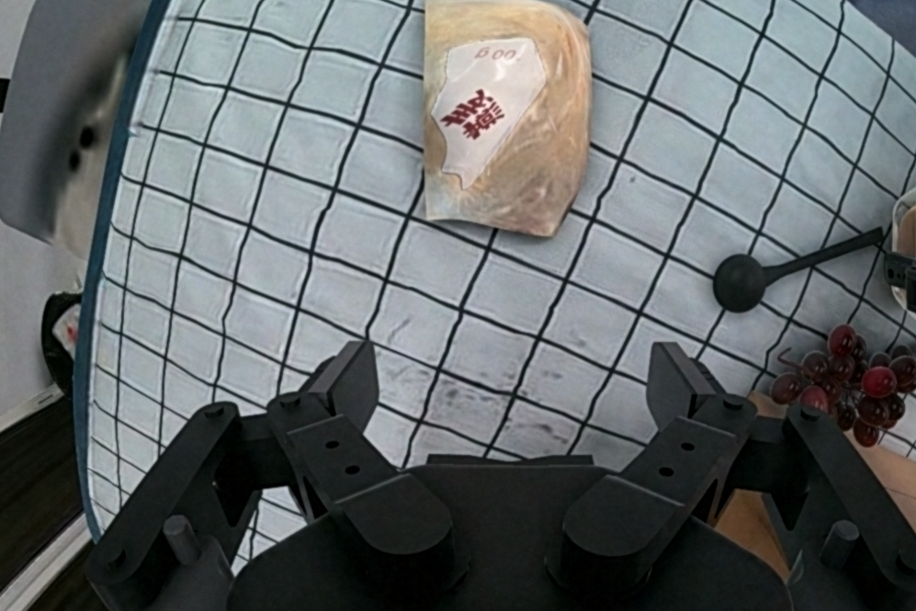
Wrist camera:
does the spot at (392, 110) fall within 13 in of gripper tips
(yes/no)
yes

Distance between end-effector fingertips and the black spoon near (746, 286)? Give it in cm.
~17.6 cm

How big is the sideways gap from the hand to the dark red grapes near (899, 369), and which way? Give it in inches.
right 9.8 in

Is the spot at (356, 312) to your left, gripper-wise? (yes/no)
yes

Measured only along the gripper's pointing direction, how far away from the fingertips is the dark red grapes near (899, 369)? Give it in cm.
~8.2 cm

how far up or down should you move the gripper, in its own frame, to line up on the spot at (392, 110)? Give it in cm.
up 9.1 cm

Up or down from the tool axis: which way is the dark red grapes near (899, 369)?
down

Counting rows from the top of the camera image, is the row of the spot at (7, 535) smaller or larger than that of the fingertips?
larger

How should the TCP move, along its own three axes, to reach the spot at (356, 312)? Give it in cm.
left 9.4 cm; down 2.4 cm; forward 12.3 cm

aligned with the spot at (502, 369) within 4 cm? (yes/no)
no

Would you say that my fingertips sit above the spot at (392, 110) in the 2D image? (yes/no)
no

